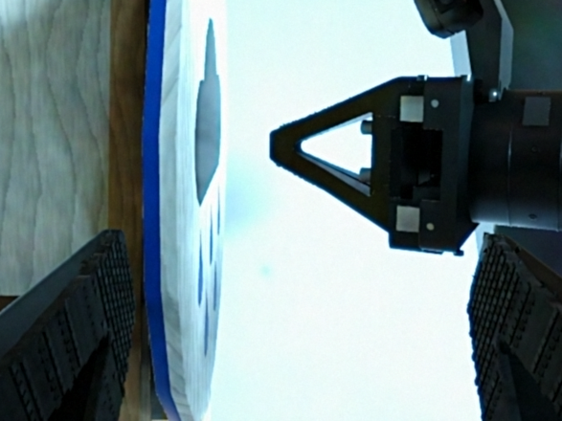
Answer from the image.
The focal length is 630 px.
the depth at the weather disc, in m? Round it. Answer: 0.11 metres
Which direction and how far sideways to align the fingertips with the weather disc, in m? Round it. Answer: left: 0.02 metres
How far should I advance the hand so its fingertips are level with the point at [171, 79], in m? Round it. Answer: 0.03 metres
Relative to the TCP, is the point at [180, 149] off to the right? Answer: nope
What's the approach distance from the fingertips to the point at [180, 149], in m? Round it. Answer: 0.02 metres
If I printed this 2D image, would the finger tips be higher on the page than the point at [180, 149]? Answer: nope
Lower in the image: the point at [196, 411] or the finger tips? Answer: the point at [196, 411]
